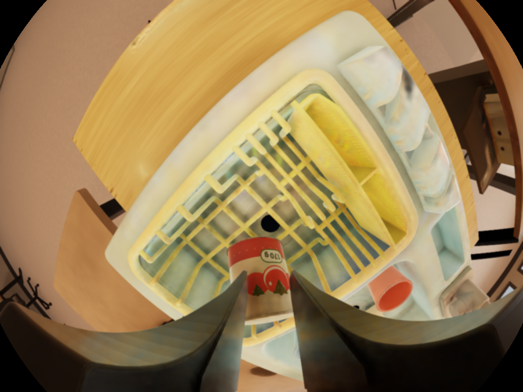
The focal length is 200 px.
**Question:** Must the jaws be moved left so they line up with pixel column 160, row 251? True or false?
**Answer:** true

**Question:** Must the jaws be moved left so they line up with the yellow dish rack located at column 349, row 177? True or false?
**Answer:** false

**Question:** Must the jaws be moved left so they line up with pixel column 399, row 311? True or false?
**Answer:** false

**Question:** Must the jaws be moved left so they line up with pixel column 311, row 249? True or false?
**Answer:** false

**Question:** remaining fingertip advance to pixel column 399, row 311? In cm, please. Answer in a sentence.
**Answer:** The fingertips would draw level with pixel column 399, row 311 after a forward move of 0.9 centimeters.

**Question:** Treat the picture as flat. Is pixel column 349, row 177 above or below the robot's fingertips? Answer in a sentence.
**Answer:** Pixel column 349, row 177 appears above the robot's fingertips in the picture.

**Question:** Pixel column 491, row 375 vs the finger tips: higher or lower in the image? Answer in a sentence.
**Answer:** In the image, pixel column 491, row 375 appears lower than the finger tips.

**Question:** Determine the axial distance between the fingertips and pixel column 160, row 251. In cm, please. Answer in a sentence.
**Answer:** Depth-wise, along the approach, pixel column 160, row 251 lies in front of the fingers by 1.7 centimeters.

